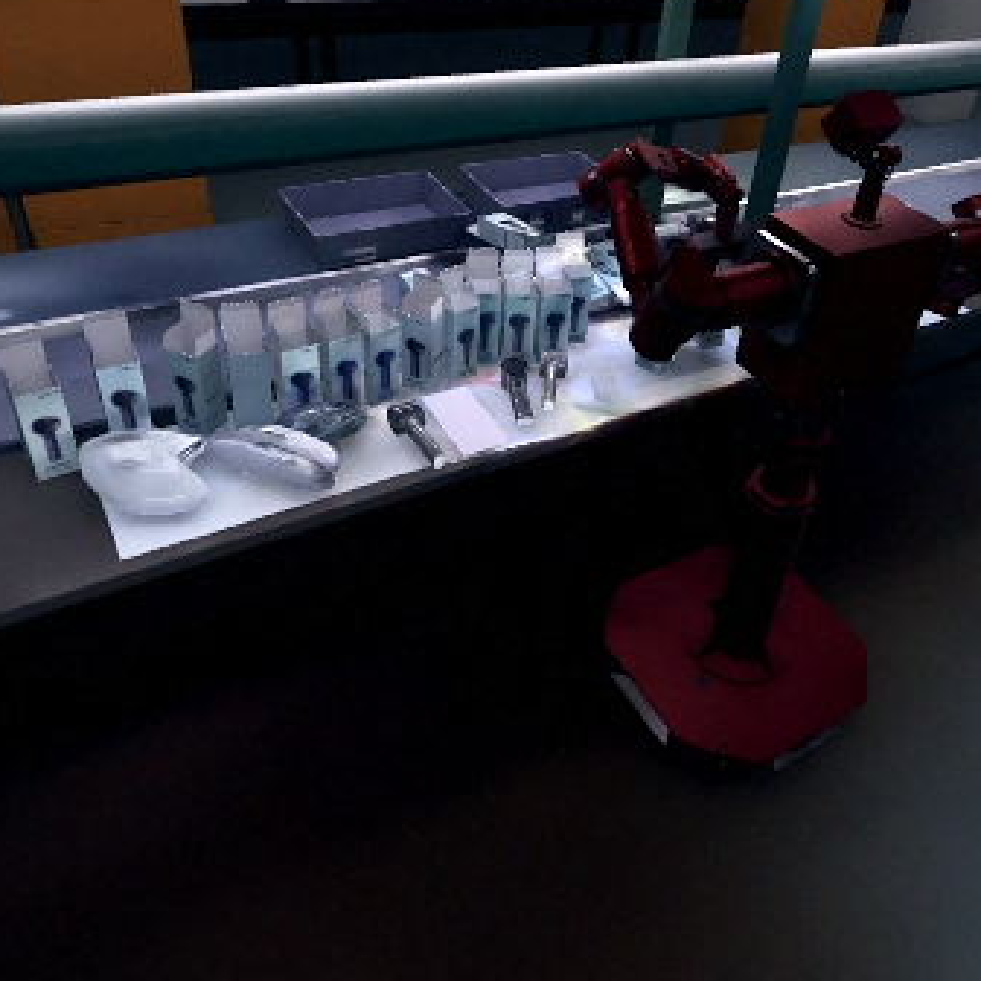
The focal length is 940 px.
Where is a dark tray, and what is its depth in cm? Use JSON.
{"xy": [347, 213], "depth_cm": 260.0}
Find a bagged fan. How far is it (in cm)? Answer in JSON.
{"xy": [269, 458], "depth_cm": 168.4}
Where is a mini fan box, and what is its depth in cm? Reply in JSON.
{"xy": [548, 330], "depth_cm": 209.9}
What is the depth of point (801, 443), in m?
1.819
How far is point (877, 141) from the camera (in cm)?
154.9
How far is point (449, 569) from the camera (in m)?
2.605
